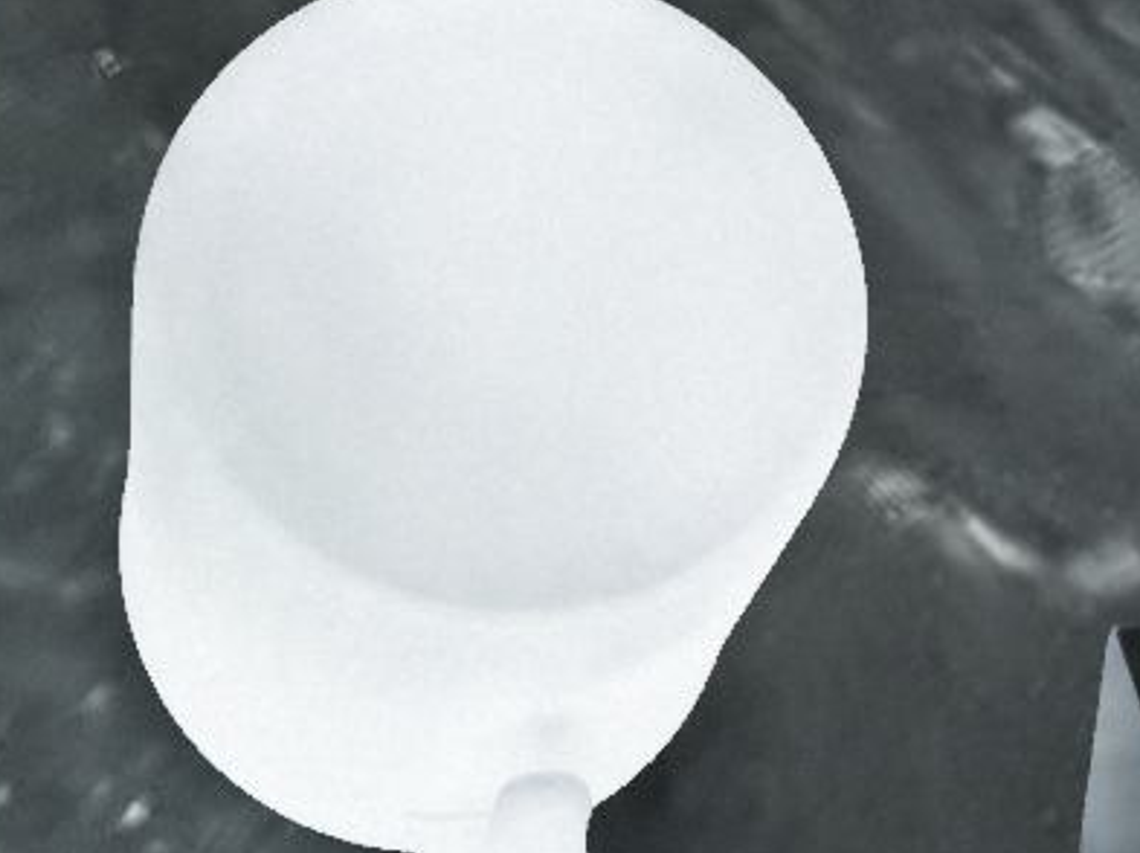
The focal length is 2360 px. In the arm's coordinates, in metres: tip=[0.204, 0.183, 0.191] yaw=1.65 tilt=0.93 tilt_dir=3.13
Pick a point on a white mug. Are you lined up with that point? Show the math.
White mug: at (372, 297)
Going straight down, the gripper lands at: (373, 822)
Gap right in the picture ≈ -0.005 m
Gap up in the picture ≈ 0.034 m
Picture right, in the arm's axes = (cos(yaw), sin(yaw)) = (cos(1.65), sin(1.65)) = (-0.079, 0.997)
Picture up, in the arm's axes = (-sin(yaw), cos(yaw)) = (-0.997, -0.079)
Move = gap right × picture right + gap up × picture up = -0.005 × (-0.079, 0.997) + 0.034 × (-0.997, -0.079) = (-0.034, -0.008) m
Goal = tip + move = (0.204, 0.183) + (-0.034, -0.008) = (0.170, 0.175) m
Length of the move = √((-0.034)² + (-0.008)²) = 0.035 m
Lined up (within 0.02 m)? 0.035 ≥ 0.02, so no
